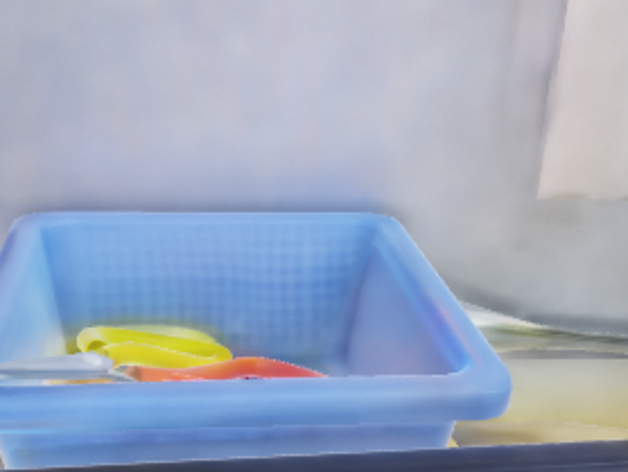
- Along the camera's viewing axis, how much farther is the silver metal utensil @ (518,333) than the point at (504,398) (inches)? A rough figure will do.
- 7 inches.
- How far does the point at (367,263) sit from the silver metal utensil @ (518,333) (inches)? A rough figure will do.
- 3 inches.
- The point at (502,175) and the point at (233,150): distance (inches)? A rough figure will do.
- 5 inches.
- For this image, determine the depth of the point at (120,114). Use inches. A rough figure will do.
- 16 inches.
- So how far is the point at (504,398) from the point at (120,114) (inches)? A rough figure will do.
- 8 inches.
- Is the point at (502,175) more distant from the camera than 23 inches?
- No.
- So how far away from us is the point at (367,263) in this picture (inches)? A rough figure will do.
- 17 inches.
